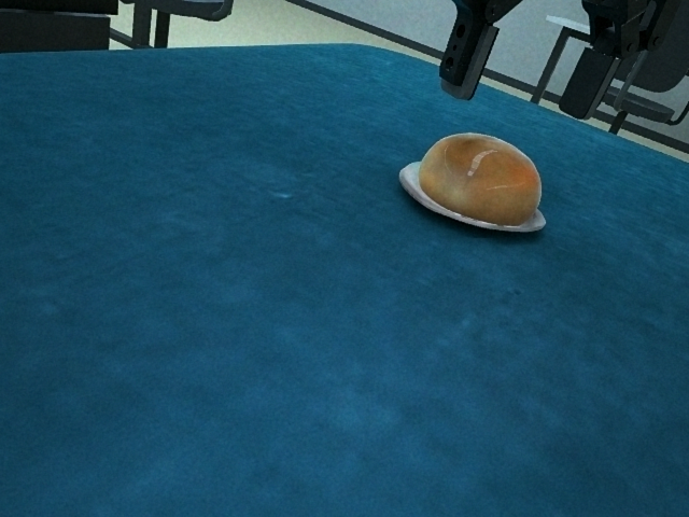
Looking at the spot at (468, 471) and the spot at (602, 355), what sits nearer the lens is the spot at (468, 471).
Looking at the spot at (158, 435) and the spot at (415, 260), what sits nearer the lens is the spot at (158, 435).
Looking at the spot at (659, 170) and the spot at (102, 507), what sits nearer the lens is the spot at (102, 507).
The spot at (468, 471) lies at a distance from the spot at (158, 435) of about 0.090 meters.
